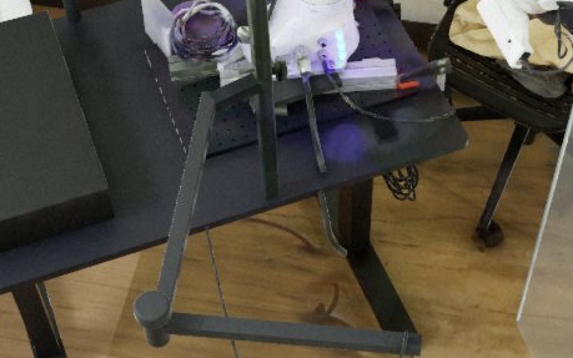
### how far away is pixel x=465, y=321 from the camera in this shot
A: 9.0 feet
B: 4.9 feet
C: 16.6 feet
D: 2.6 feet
A: 9.0 feet

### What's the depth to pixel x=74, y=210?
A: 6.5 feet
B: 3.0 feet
A: 6.5 feet

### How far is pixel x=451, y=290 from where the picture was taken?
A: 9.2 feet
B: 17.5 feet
A: 9.2 feet

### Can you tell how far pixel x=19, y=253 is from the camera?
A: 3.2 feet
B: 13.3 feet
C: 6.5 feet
C: 6.5 feet

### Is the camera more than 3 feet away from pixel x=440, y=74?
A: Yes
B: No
A: Yes

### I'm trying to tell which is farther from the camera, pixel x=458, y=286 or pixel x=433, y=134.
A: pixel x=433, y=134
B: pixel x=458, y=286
B: pixel x=458, y=286

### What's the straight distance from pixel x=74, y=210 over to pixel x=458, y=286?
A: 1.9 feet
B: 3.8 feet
B: 3.8 feet

